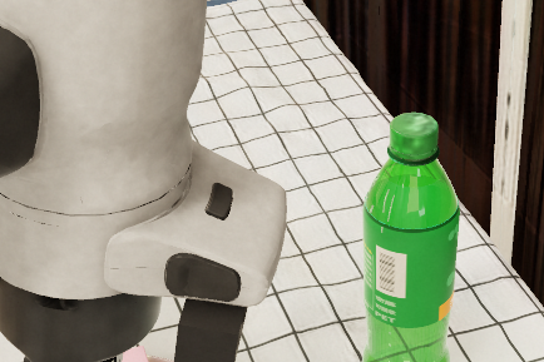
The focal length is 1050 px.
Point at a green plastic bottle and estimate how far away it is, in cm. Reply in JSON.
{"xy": [400, 336], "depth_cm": 69.4}
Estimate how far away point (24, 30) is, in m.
0.35
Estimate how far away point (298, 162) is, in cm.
101.1
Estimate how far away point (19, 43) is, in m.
0.35
